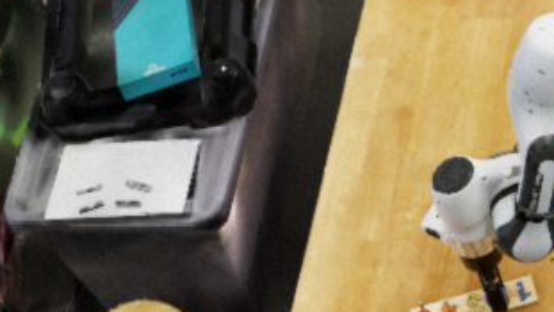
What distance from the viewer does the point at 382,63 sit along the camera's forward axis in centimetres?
371.3

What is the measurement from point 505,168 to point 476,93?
58.3 centimetres

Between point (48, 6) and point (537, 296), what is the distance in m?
1.53

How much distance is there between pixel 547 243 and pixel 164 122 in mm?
1288

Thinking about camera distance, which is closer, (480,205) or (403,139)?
(480,205)

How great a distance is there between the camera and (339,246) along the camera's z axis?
137.50 inches

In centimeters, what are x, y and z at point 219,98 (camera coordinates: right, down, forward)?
(-11.6, -11.6, 403.2)

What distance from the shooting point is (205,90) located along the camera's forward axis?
4045mm

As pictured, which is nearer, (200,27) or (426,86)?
(426,86)

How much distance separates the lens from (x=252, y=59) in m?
4.13

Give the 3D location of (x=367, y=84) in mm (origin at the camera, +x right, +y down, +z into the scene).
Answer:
(170, -133, 3692)

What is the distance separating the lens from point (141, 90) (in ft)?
13.25

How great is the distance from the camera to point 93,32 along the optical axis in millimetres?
4354

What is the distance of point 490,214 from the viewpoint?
3.06 meters

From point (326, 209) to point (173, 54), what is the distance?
0.66 meters

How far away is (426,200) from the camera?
3501 mm

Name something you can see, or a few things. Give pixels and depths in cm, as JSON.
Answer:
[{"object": "wooden holder", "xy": [467, 307], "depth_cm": 333.4}]

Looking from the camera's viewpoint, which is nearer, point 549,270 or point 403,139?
point 549,270
